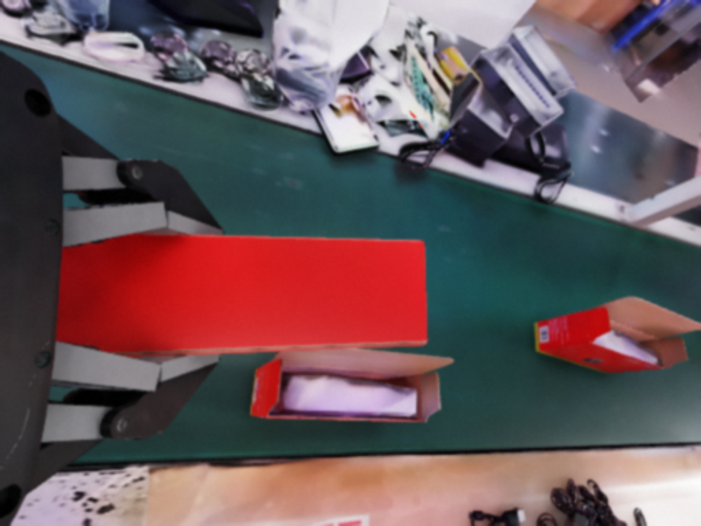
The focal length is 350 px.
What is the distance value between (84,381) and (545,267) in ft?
2.121

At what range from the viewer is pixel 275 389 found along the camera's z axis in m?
0.270

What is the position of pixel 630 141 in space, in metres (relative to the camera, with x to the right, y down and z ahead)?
(0.696, -0.301, 0.880)

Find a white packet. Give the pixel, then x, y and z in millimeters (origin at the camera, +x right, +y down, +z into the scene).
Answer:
(368, 402), at (17, 128, 327)

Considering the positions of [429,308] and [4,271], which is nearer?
[4,271]

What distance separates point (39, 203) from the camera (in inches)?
2.52

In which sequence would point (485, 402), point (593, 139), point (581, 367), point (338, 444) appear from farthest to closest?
point (593, 139), point (581, 367), point (485, 402), point (338, 444)

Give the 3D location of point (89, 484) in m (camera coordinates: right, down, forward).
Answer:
(-0.210, 0.178, 0.284)

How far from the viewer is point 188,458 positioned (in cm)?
32.0

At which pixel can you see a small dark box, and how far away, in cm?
[468,129], 57.8 cm

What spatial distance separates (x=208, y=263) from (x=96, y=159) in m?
0.048

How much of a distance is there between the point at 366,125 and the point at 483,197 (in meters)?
0.234

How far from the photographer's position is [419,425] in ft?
1.360

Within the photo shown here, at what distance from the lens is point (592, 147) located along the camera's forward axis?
796 mm

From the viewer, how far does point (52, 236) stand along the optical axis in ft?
0.217

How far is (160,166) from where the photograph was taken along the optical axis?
0.117 m

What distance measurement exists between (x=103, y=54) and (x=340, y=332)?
0.474 m

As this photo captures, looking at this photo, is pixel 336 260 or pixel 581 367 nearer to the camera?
pixel 336 260

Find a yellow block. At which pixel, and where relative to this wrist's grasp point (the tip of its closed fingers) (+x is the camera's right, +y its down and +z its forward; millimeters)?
(452, 63), offset (254, -377, 488)

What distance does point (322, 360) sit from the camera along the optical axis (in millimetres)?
293
